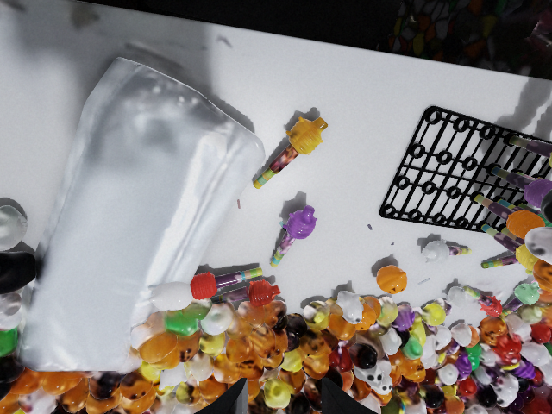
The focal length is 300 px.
Operator: How far is the black grid rack at (428, 114) from the tool's pointing line, up or down, in the wrist camera image? Use cm. No need to be exact.
Robot: 16 centimetres up
Operator: The surface at (386, 359) is on the left or the right of the end effector?
Robot: right
Operator: Which direction along each gripper axis, and how far, to get the fingertips on the surface at (433, 216)? Use cm. No need to be exact.
Robot: 18 centimetres right, 5 centimetres up, 23 centimetres forward
